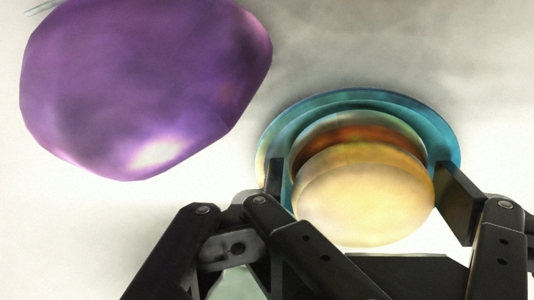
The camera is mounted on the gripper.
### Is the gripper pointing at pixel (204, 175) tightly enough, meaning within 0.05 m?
No

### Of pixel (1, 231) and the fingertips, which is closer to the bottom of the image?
Pixel (1, 231)

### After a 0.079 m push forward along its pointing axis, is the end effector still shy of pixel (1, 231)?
No

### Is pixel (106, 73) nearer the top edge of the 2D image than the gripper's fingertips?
Yes

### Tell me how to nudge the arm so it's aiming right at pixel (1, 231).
0.226 m to the left, 0.063 m down

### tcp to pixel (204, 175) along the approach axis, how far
0.018 m

